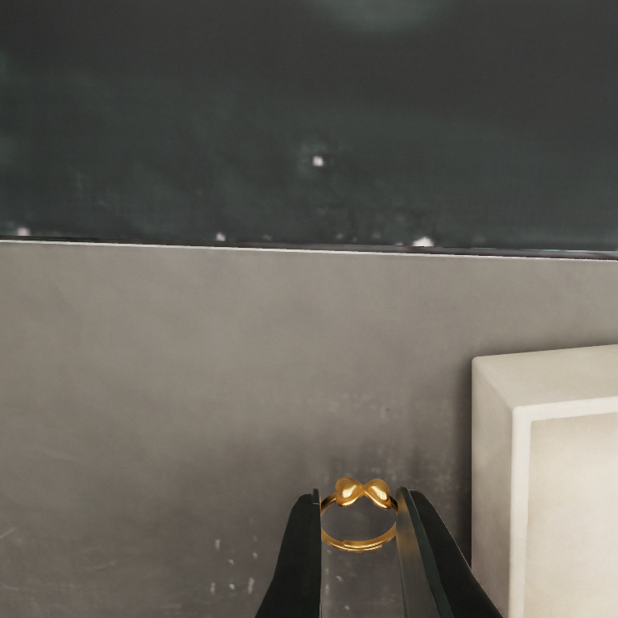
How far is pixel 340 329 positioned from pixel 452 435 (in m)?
0.048

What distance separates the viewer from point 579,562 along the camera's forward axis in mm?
145

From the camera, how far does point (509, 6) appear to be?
0.101m

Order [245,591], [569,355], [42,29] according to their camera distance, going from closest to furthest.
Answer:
[42,29], [569,355], [245,591]

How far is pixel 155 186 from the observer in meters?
0.112

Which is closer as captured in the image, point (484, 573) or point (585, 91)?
point (585, 91)

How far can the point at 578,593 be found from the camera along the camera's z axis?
0.149 metres

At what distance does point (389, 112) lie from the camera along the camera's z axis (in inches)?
4.22

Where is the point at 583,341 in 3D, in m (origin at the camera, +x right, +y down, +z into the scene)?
(0.077, 0.009, 0.127)

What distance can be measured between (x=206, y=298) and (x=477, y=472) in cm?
9.2

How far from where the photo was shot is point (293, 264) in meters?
0.120

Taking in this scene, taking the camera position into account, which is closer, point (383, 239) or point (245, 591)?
point (383, 239)

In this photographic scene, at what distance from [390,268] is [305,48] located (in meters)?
0.056

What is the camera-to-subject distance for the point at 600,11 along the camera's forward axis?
0.101 m

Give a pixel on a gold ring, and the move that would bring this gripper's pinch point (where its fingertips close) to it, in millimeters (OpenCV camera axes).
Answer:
(350, 496), offset (-3, -14, -11)

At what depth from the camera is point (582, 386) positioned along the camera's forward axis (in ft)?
0.346

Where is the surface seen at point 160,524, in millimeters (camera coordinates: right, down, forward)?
(-48, 69, 146)

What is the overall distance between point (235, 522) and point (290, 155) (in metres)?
0.113
